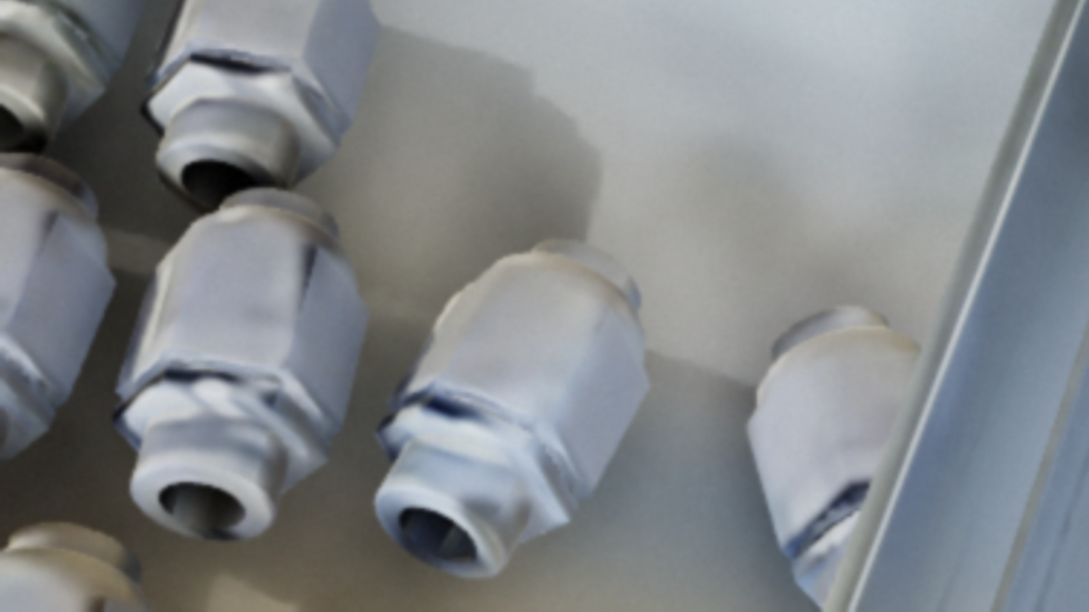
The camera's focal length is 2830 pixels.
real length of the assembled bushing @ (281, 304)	4.7 cm
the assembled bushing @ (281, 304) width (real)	2.9 cm
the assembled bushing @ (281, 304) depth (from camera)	35.5 cm
